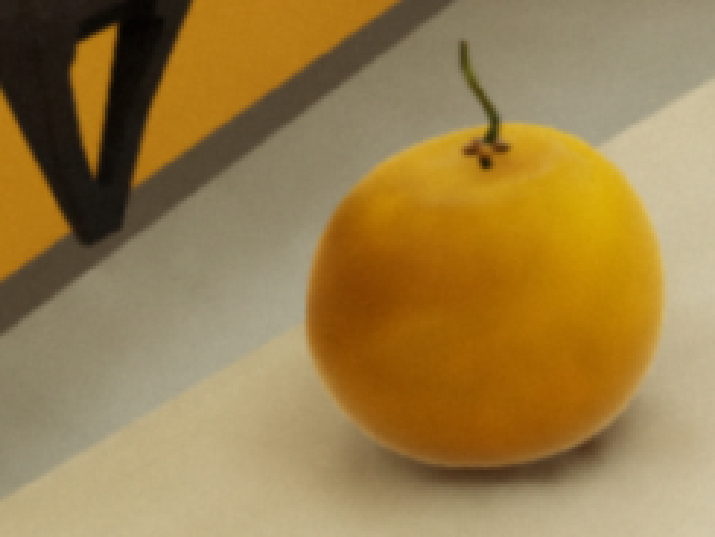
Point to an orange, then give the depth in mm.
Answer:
(450, 249), 451 mm

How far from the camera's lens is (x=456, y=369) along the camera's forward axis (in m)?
0.452

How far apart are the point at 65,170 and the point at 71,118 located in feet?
0.052

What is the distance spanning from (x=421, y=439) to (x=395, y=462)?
2.3 cm

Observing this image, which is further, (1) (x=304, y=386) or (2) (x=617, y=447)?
(1) (x=304, y=386)

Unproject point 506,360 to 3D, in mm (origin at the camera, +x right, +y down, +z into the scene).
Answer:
(29, 18, 451)

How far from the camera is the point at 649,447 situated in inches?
18.92

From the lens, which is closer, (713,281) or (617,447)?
(617,447)

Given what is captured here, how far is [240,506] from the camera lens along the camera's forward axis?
477 millimetres

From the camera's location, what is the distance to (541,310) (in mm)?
449

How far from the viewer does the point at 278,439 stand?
503mm

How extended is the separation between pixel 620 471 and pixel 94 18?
19.0 centimetres

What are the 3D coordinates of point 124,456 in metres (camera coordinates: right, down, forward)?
(-0.051, 0.041, 0.504)

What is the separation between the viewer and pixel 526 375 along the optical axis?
45.2cm

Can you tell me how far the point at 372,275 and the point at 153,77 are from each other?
6.37 inches

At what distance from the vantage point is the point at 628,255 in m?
0.460

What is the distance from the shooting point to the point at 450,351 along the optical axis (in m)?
0.451
